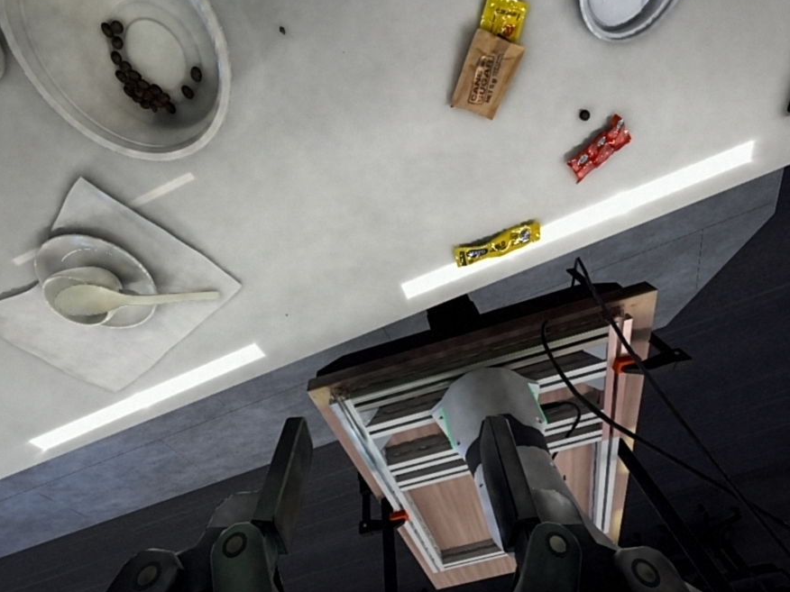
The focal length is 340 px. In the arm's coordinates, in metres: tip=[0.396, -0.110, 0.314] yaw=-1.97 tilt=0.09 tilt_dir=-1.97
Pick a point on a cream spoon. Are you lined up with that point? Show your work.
Cream spoon: pixel (76, 298)
Where the gripper would land: (376, 203)
Offset right in the picture ~ -0.313 m
Offset up in the picture ~ -0.070 m
Picture right, in the arm's axes = (cos(yaw), sin(yaw)) = (cos(-1.97), sin(-1.97)) = (-0.389, -0.921)
Picture up, in the arm's axes = (-sin(yaw), cos(yaw)) = (0.921, -0.389)
Move = offset right * picture right + offset up * picture up = -0.313 * (-0.389, -0.921) + (-0.070) * (0.921, -0.389) = (0.057, 0.316) m
Goal = tip + move = (0.396, -0.110) + (0.057, 0.316) = (0.453, 0.206) m
Length of the move = sqrt(0.057**2 + 0.316**2) = 0.321 m
Lined up (within 0.02 m)? 0.321 >= 0.02, so no
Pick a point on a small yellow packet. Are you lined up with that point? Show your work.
Small yellow packet: pixel (506, 18)
Where the gripper would land: (376, 203)
Offset right in the picture ~ 0.120 m
Offset up in the picture ~ 0.159 m
Picture right, in the arm's axes = (cos(yaw), sin(yaw)) = (cos(-1.97), sin(-1.97)) = (-0.389, -0.921)
Picture up, in the arm's axes = (-sin(yaw), cos(yaw)) = (0.921, -0.389)
Move = offset right * picture right + offset up * picture up = 0.120 * (-0.389, -0.921) + 0.159 * (0.921, -0.389) = (0.100, -0.172) m
Goal = tip + move = (0.396, -0.110) + (0.100, -0.172) = (0.496, -0.282) m
Length of the move = sqrt(0.100**2 + (-0.172)**2) = 0.199 m
Lined up (within 0.02 m)? 0.199 >= 0.02, so no
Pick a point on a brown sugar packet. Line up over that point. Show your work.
Brown sugar packet: pixel (486, 96)
Where the gripper would land: (376, 203)
Offset right in the picture ~ 0.109 m
Offset up in the picture ~ 0.101 m
Picture right, in the arm's axes = (cos(yaw), sin(yaw)) = (cos(-1.97), sin(-1.97)) = (-0.389, -0.921)
Picture up, in the arm's axes = (-sin(yaw), cos(yaw)) = (0.921, -0.389)
Move = offset right * picture right + offset up * picture up = 0.109 * (-0.389, -0.921) + 0.101 * (0.921, -0.389) = (0.051, -0.140) m
Goal = tip + move = (0.396, -0.110) + (0.051, -0.140) = (0.447, -0.250) m
Length of the move = sqrt(0.051**2 + (-0.140)**2) = 0.149 m
Lined up before moving (within 0.02 m)? 0.149 >= 0.02, so no
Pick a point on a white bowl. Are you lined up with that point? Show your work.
White bowl: pixel (174, 17)
Where the gripper would land: (376, 203)
Offset right in the picture ~ -0.164 m
Offset up in the picture ~ 0.158 m
Picture right, in the arm's axes = (cos(yaw), sin(yaw)) = (cos(-1.97), sin(-1.97)) = (-0.389, -0.921)
Picture up, in the arm's axes = (-sin(yaw), cos(yaw)) = (0.921, -0.389)
Move = offset right * picture right + offset up * picture up = -0.164 * (-0.389, -0.921) + 0.158 * (0.921, -0.389) = (0.209, 0.090) m
Goal = tip + move = (0.396, -0.110) + (0.209, 0.090) = (0.605, -0.020) m
Length of the move = sqrt(0.209**2 + 0.090**2) = 0.228 m
Lined up (within 0.02 m)? 0.228 >= 0.02, so no
